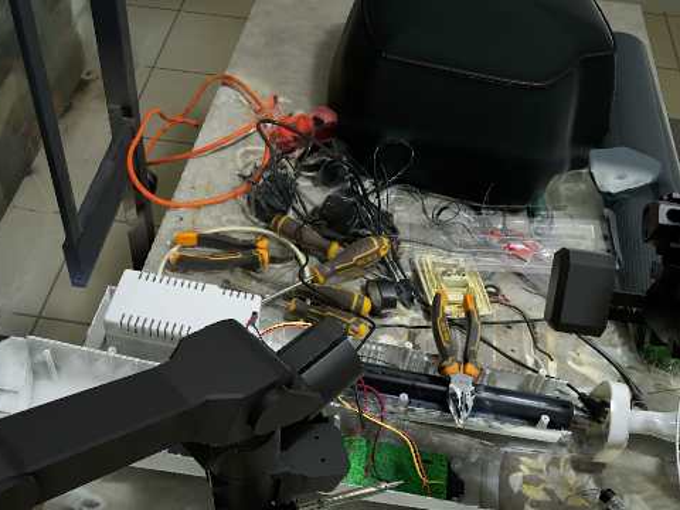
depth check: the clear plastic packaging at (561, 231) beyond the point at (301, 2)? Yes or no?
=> No.
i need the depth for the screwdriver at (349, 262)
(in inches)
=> ~39.7 inches.
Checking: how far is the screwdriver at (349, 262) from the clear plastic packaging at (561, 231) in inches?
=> ~11.3 inches.
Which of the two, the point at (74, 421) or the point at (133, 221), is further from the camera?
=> The point at (133, 221).
